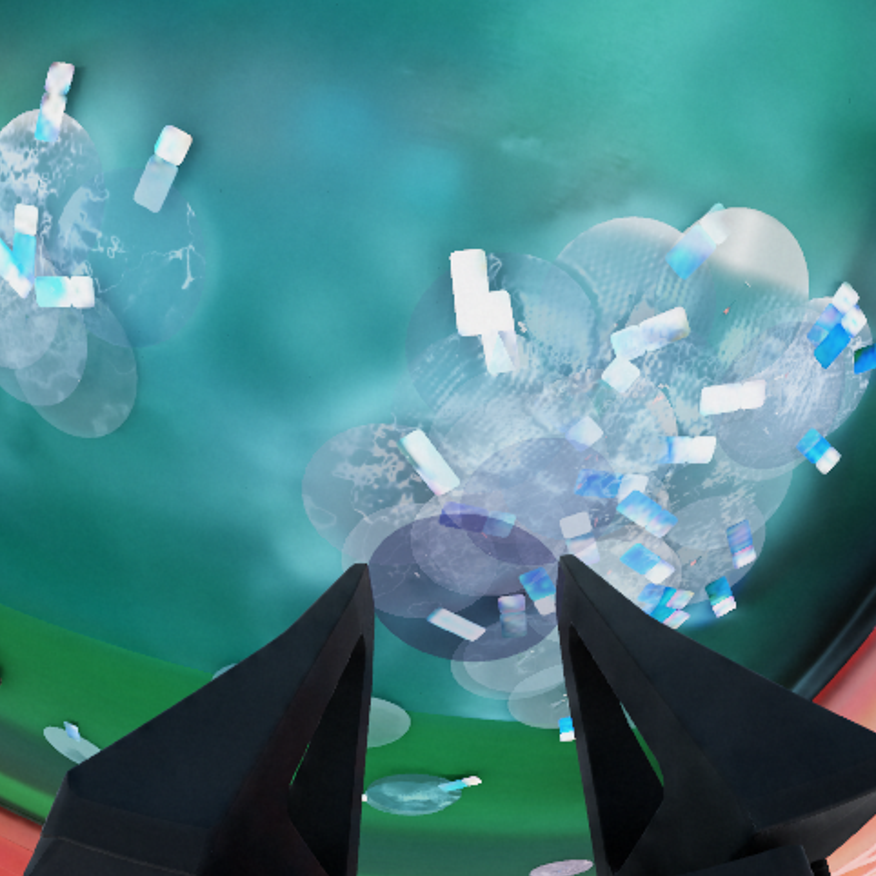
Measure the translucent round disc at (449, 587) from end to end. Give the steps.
True size ≈ 3.9 cm
Opposite edges: (371, 587), (563, 587)
Size in the image = 563 - 371 = 192 px
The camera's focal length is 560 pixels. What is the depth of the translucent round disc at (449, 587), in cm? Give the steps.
Distance from the camera = focal length * true size / size in the image = 560 * 3.9 / 192 = 11.4 cm
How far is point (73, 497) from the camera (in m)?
0.143
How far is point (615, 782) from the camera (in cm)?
8.0
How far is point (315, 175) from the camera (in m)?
0.109
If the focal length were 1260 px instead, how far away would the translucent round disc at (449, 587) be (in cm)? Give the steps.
Distance from the camera = focal length * true size / size in the image = 1260 * 3.9 / 192 = 25.6 cm
